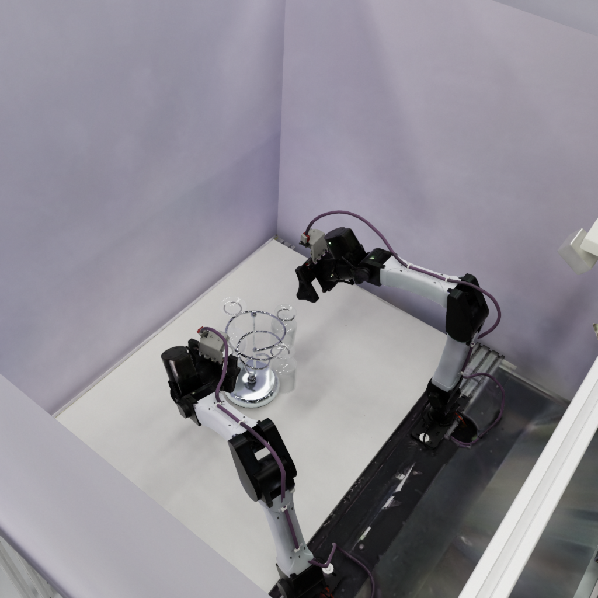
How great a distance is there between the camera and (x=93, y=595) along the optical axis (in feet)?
4.013

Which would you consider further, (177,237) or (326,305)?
(326,305)

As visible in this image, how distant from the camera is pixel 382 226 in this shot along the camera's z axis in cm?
196.4

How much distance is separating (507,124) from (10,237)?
1.091 meters

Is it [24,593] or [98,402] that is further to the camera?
[24,593]

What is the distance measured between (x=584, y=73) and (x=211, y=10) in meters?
0.802

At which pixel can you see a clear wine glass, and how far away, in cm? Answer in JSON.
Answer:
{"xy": [279, 373], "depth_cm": 160.6}

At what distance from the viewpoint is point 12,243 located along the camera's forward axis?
1.370 meters

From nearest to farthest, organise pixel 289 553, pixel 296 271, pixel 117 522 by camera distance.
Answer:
pixel 117 522
pixel 289 553
pixel 296 271

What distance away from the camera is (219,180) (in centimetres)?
186.1

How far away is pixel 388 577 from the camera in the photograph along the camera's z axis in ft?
4.954

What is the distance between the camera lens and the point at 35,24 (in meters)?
1.172

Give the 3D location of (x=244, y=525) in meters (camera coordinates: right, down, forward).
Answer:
(-0.125, 0.524, 1.576)

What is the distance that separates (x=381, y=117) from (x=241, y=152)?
399 mm

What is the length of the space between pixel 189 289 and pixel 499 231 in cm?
89.1

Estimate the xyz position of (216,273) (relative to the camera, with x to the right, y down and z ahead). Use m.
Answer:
(-0.254, -0.078, 2.092)

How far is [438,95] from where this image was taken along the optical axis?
1.592m

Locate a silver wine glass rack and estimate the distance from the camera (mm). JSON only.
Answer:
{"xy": [245, 393], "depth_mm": 1803}

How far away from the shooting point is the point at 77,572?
118.0cm
